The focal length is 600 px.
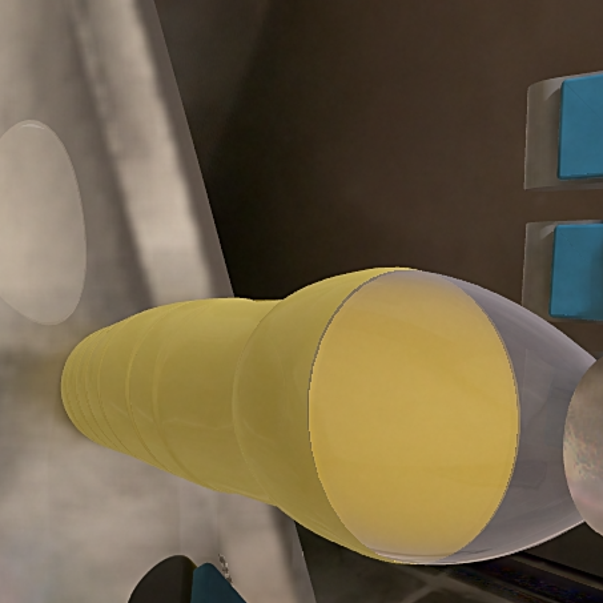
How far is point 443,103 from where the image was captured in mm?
292

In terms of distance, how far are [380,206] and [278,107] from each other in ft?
0.337

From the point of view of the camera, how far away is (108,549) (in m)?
0.264

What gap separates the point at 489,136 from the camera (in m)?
0.278

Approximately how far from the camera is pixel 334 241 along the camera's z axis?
14.75 inches

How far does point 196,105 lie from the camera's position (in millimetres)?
462

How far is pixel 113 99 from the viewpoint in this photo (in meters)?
0.289

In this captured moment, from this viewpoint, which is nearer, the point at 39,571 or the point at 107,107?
the point at 39,571

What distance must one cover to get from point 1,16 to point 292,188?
19.1 centimetres

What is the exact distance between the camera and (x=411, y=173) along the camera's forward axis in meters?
0.316

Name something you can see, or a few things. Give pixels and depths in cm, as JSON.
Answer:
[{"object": "yellow detergent bottle", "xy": [426, 439], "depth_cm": 9.4}]

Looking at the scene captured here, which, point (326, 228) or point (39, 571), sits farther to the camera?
point (326, 228)

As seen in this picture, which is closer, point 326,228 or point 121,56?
point 121,56

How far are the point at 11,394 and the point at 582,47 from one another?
0.266m

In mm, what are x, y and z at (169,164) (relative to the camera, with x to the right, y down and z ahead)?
(-66, -68, 296)

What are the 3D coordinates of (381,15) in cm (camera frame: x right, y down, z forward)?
(3.7, -14.0, 30.8)

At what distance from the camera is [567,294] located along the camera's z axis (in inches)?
5.88

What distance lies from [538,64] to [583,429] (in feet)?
0.694
